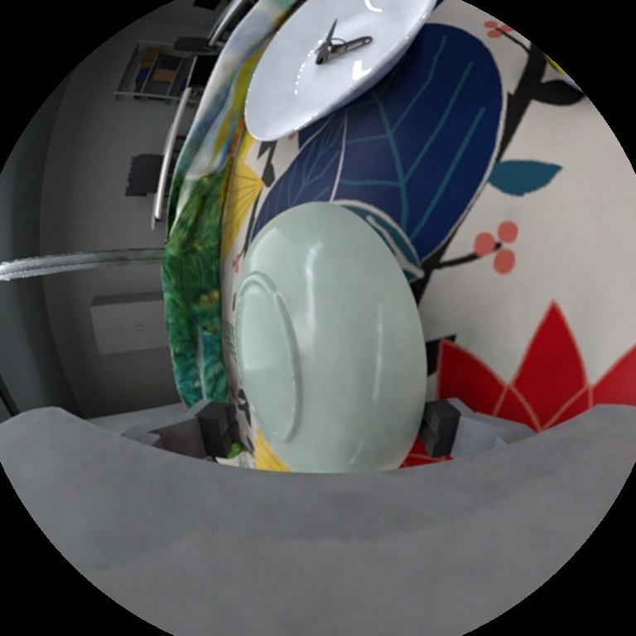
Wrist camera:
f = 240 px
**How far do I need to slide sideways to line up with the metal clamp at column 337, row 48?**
From here, 10 mm to the right.

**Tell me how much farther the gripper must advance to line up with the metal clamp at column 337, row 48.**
43 mm.

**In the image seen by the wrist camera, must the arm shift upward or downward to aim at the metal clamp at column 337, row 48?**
Go up.

